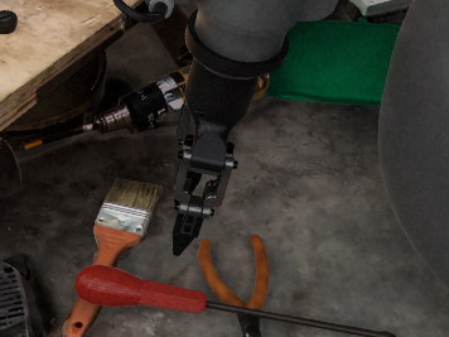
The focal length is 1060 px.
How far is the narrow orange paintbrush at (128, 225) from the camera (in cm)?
101.9
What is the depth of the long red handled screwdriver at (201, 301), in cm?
90.8
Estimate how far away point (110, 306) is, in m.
0.914
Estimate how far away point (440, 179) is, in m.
0.827
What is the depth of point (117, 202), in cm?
101.9
